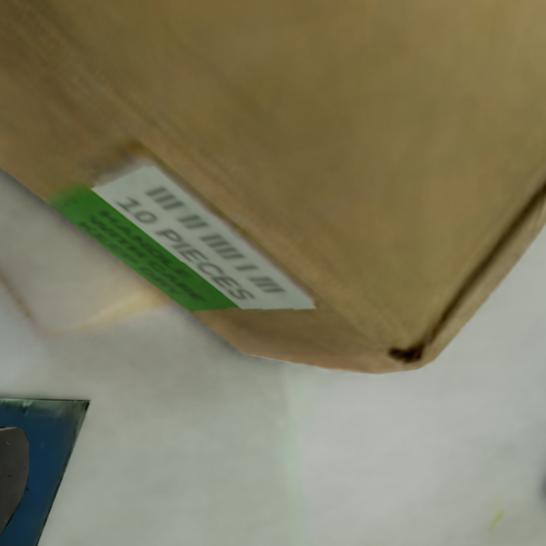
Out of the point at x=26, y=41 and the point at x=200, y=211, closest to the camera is the point at x=26, y=41.
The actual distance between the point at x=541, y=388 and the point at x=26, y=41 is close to 229 mm.
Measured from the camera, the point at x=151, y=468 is 241 mm away.
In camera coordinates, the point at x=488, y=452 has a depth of 287 mm.
